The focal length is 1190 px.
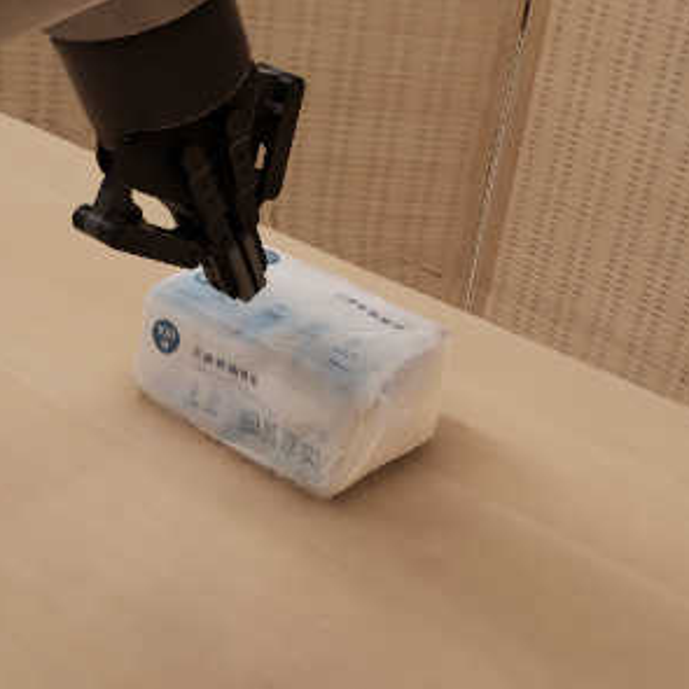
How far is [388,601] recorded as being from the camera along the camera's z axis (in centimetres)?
54.2

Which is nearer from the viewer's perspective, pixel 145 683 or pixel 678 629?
pixel 145 683

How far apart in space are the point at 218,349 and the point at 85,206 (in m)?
0.132

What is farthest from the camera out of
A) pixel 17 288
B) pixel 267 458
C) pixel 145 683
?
pixel 17 288

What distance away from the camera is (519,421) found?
689 mm

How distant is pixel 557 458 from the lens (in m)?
0.659

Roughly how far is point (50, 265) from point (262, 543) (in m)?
0.310

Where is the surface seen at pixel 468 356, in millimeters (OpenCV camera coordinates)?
(79, 8, 750)

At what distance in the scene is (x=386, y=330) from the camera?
0.615 m

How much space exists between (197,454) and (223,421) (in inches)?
0.85

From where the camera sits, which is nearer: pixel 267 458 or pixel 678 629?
pixel 678 629

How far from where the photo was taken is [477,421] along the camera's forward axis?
26.92 inches

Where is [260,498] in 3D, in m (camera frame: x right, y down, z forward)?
(-0.042, 0.077, 0.599)

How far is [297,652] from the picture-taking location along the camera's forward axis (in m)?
0.508

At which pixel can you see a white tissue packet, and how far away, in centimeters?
(349, 384), 57.8 centimeters

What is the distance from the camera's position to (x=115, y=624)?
1.678ft

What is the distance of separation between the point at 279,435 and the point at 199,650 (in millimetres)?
137

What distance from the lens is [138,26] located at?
43.6 cm
